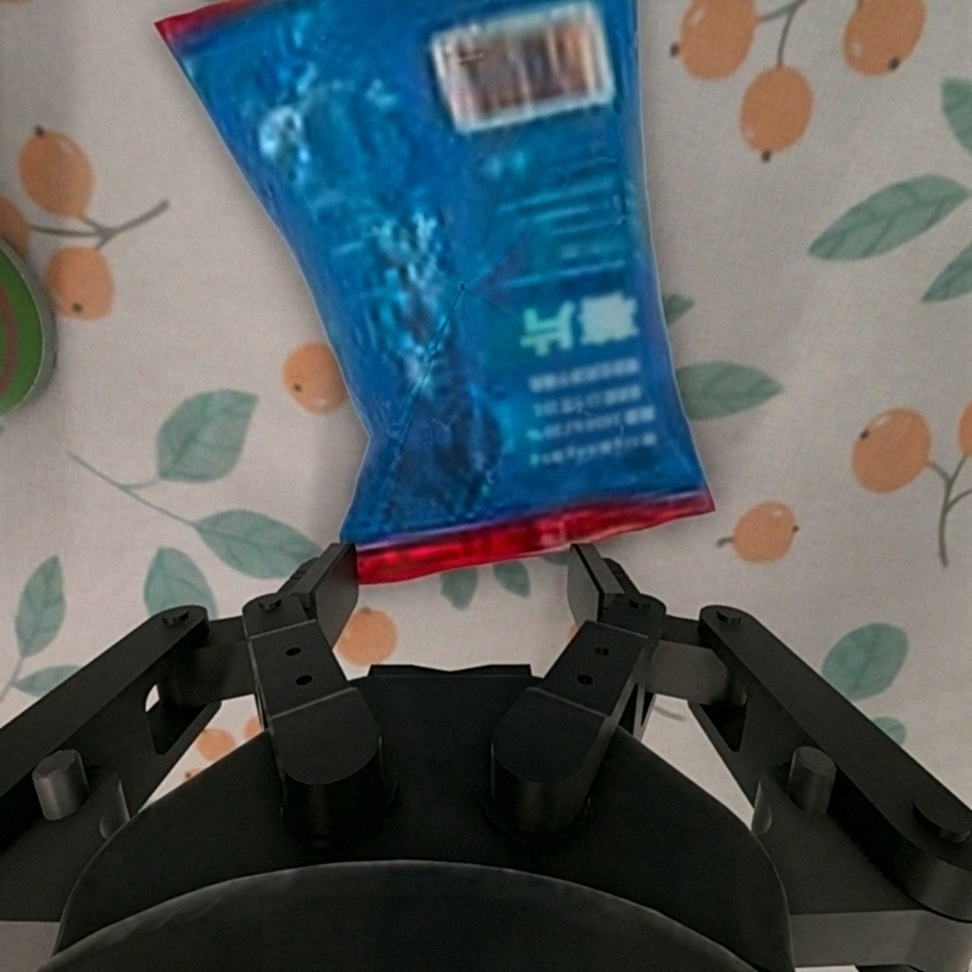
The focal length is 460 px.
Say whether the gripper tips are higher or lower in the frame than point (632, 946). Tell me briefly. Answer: The gripper tips are higher in the frame.
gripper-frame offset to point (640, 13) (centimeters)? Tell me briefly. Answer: Move 5.1 cm right, 16.0 cm up and 1.4 cm forward.
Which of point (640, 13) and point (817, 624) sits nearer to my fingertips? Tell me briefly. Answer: point (817, 624)
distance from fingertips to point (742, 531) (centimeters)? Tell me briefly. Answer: 10.4 cm in a straight line.
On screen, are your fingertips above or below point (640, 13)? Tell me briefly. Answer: The fingertips appear below point (640, 13) in the image.
